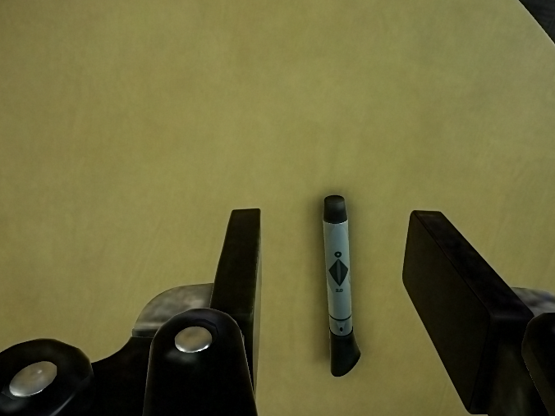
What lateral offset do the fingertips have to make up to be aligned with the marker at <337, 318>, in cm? right 3
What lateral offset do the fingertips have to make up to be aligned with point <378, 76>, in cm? right 4
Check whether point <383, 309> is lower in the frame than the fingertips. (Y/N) Y
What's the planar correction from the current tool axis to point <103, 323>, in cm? left 14, down 15
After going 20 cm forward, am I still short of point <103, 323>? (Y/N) N
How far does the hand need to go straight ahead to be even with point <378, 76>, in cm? 13
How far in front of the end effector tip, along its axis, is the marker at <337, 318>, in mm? 113
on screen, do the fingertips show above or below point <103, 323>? above
